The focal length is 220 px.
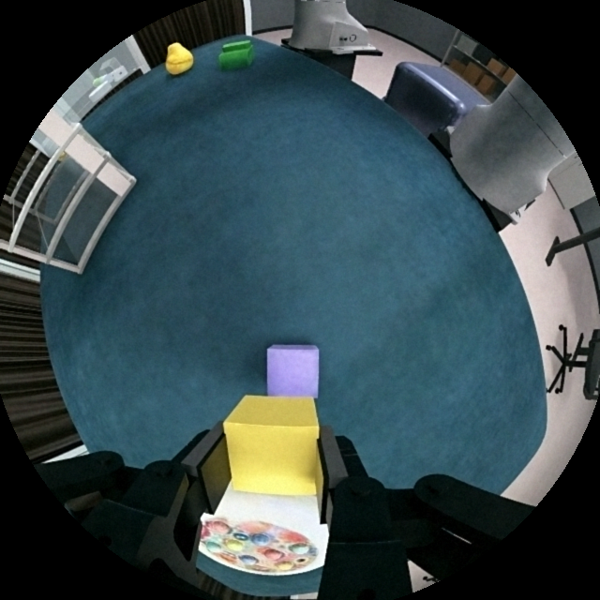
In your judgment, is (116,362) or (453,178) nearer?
(116,362)

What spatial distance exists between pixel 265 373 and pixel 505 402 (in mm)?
318

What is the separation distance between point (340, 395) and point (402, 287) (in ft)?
0.382

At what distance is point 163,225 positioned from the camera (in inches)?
7.89

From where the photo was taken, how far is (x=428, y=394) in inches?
7.04

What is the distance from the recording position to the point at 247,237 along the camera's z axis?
19.7 centimetres

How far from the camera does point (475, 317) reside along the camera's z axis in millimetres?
188

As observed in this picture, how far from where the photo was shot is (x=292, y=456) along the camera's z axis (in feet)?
0.210

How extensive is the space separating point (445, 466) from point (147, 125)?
27.22 inches

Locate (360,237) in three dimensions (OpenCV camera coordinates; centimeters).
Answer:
(5.8, -6.0, 19.7)

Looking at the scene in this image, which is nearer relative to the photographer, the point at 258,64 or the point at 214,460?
the point at 214,460

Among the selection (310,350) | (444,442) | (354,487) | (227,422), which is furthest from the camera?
(444,442)

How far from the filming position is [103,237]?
0.201 m

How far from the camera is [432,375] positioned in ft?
0.594

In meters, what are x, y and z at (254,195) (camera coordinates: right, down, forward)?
(-0.047, -0.108, 0.203)

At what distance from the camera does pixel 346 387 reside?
181 mm

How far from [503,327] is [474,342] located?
0.206 feet
